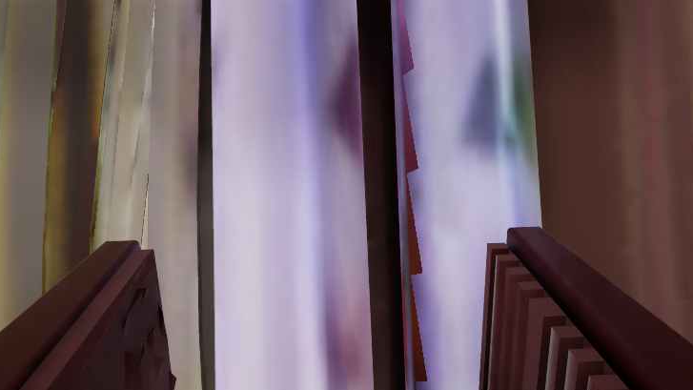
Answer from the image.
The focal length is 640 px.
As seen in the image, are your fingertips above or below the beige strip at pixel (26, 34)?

Below

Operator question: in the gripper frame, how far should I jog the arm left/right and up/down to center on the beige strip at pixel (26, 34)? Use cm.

Left by 6.3 cm, up by 3.2 cm

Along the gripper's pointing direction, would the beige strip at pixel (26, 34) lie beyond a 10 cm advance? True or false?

False

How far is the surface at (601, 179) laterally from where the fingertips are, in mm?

Right by 63 mm

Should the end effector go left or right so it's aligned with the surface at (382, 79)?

Right

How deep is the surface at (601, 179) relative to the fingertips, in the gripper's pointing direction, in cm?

7.1 cm

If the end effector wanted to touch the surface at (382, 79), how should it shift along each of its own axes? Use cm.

Right by 1.4 cm, up by 2.2 cm, forward by 8.3 cm

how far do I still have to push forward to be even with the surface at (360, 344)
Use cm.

3.0 cm

